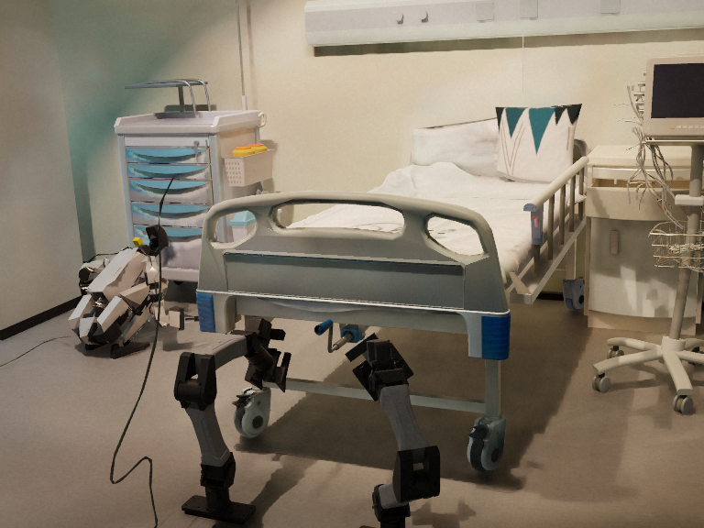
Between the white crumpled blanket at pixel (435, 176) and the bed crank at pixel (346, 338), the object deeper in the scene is the white crumpled blanket.
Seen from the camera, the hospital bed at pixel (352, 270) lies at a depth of 7.5 ft.
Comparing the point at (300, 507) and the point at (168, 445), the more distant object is the point at (168, 445).
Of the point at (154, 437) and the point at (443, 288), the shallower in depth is the point at (443, 288).
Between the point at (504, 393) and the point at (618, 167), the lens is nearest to the point at (504, 393).
